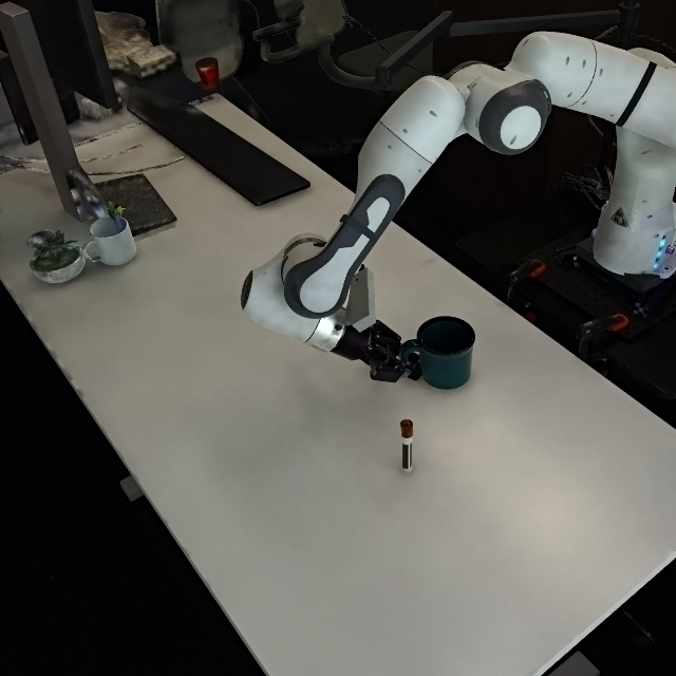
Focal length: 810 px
How much farther off is the planter near x=58, y=260 than the spot at x=312, y=430 (centimeters)? Spell it out. thirty-eight centimetres
Is it the spot at x=577, y=380 or the long black slab near x=228, y=152 that's closer to the camera? the spot at x=577, y=380
Is the dark teal mug near x=442, y=354 nearer than 280 centimetres to the camera or not? Yes or no? yes
Tell me the distance from the viewpoint to the white mug near x=112, y=247. Use centimeters. Spell it out. one hundred eighty centimetres
Answer this for the image: the spot at x=96, y=522 closer to the camera than the spot at x=373, y=494? Yes or no? no
Tell me the distance from the viewpoint to the spot at x=146, y=94. Use centimeters. Spell it out. two hundred forty-six centimetres
Guess how far the spot at x=598, y=212 is from the lens. Use centimeters. Spell it out. one hundred eighty-three centimetres
Estimate how far from the lens the spot at x=578, y=318 is. Use centimeters. Spell it out. one hundred fifty-seven centimetres
